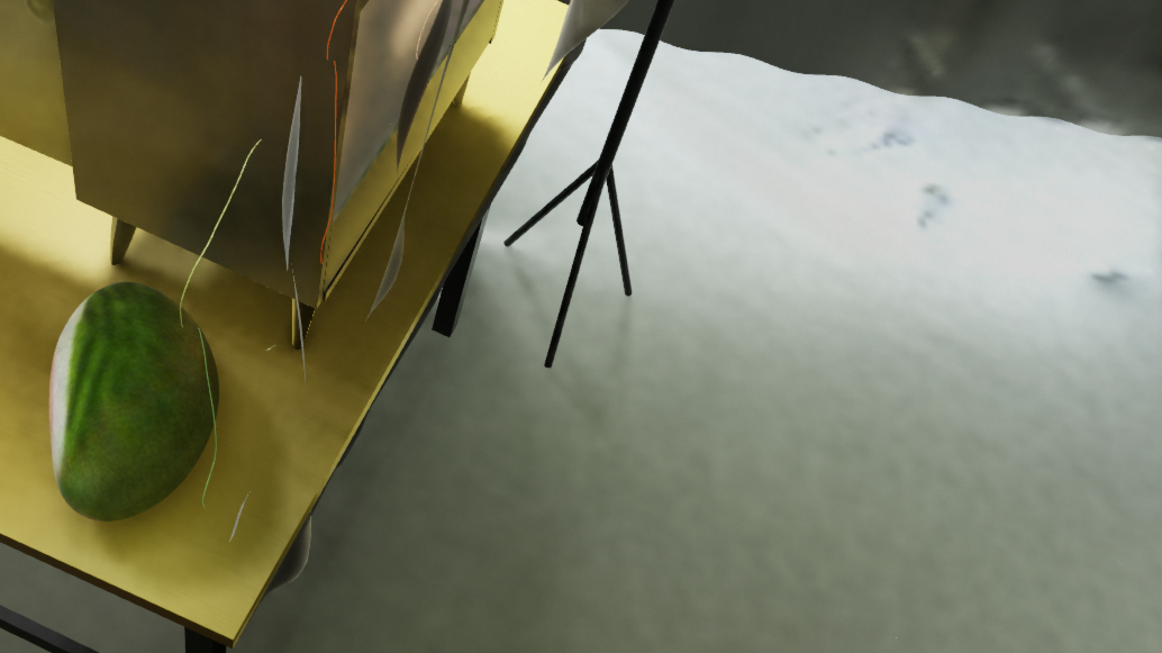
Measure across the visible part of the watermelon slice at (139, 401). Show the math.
True size ~ 18.6 cm
Opposite edges: (49, 401), (219, 401)
Apparent size = 219 - 49 = 170 px
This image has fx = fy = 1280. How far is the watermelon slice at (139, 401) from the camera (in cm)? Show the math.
Depth = focal length * true size / apparent size = 1280 * 18.6 / 170 = 140.0 cm
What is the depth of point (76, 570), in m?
1.41
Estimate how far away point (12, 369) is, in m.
1.52
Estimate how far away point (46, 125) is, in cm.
146.6
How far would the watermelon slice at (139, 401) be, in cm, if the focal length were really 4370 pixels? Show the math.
Depth = focal length * true size / apparent size = 4370 * 18.6 / 170 = 478.1 cm
